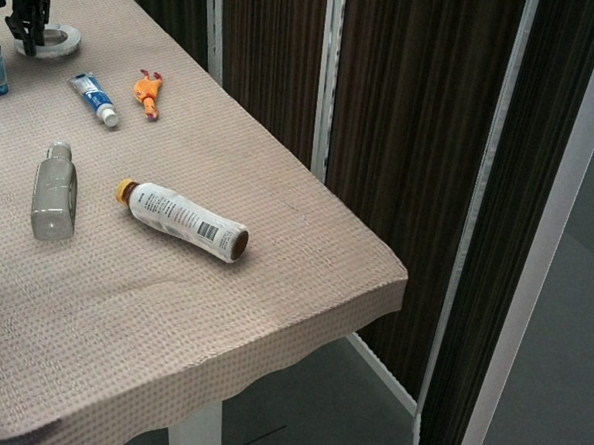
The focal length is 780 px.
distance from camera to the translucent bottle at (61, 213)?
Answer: 1.14 m, roughly.
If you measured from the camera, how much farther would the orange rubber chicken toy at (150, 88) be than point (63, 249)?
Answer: The orange rubber chicken toy at (150, 88) sits 0.32 m further back.
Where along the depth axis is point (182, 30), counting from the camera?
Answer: Depth: 2.15 m.
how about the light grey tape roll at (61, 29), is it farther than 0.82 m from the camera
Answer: yes
